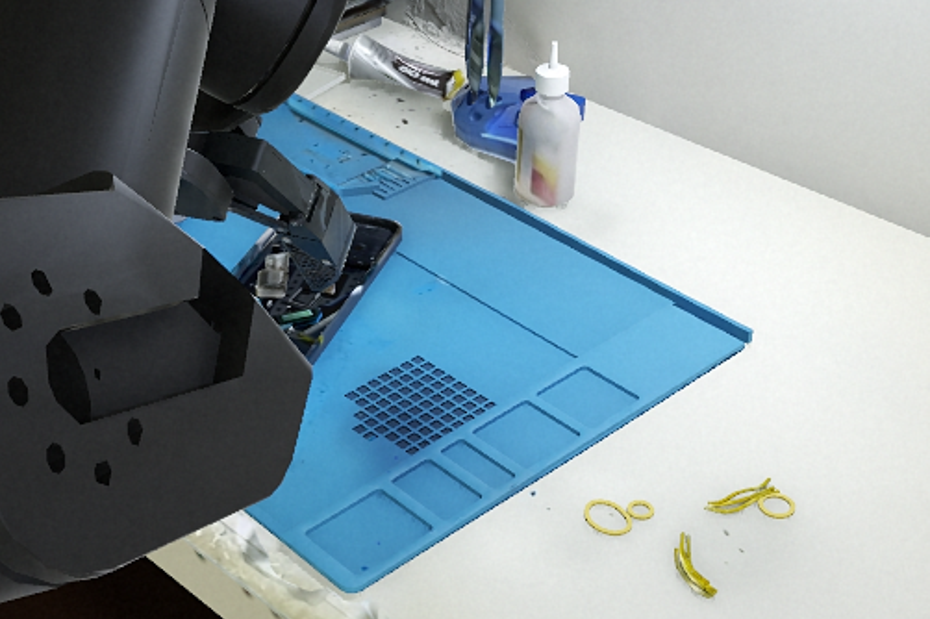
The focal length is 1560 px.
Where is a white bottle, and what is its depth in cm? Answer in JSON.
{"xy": [541, 173], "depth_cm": 96.2}
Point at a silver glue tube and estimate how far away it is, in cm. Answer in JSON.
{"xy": [434, 82], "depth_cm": 111.7}
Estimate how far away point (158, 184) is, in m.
0.426
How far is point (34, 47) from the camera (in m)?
0.425
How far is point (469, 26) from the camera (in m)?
1.002
